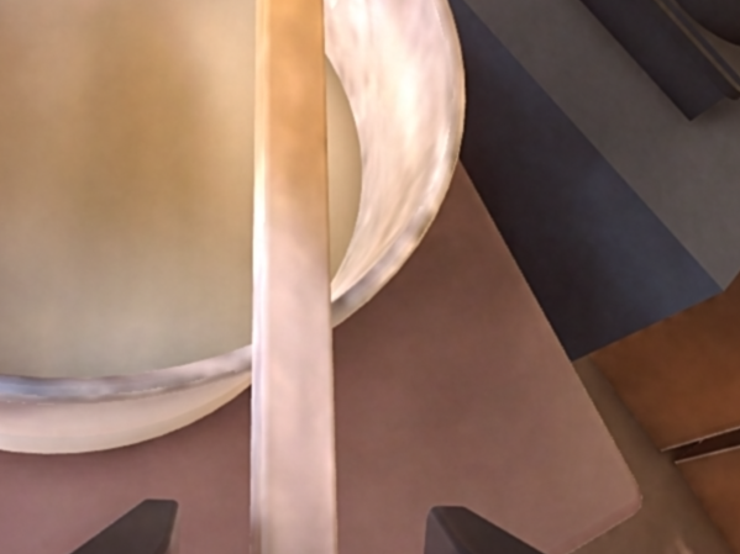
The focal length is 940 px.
What distance separates the point at (388, 161) from the camera?
=> about 18.1 cm
distance from camera to the point at (245, 25)?
=> about 19.4 cm
Which is closer: the point at (231, 357), the point at (104, 110)?
=> the point at (231, 357)
What is the distance between the camera and the point at (190, 201)?
=> about 17.2 cm
depth from camera for the point at (678, 438)
=> about 74.2 cm
what's the real distance the point at (245, 25) to the point at (678, 438)
=> about 62.9 cm
Say how far the point at (388, 161) is from the point at (4, 412).
=> about 8.6 cm
Quick one: depth of the point at (4, 412)?
=> about 13.0 cm
